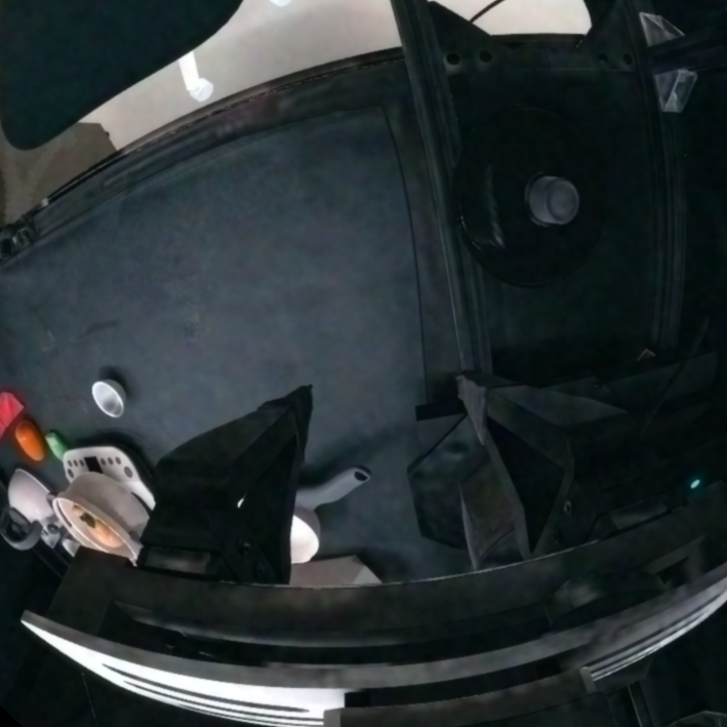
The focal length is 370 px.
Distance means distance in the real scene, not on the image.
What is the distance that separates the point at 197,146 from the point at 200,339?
0.15 m

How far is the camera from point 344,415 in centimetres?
30.1

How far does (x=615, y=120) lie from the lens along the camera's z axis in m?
0.17

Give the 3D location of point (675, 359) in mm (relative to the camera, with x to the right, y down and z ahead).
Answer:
(248, 4, 225)

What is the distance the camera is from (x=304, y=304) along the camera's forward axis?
256 mm

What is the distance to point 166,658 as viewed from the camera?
3.2 centimetres

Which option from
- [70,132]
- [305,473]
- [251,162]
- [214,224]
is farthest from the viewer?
[70,132]

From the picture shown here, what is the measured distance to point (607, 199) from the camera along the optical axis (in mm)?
201

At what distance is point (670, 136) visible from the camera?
159mm

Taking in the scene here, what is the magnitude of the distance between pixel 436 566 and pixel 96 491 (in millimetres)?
393

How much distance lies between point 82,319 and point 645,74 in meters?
0.50

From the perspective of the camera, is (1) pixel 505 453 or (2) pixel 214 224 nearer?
(1) pixel 505 453

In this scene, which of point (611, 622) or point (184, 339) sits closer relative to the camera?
point (611, 622)

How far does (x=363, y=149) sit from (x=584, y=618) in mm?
237

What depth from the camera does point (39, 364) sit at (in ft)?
1.03

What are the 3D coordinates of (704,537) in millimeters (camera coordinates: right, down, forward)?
(71, 40, 49)

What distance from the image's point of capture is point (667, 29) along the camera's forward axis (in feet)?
0.36
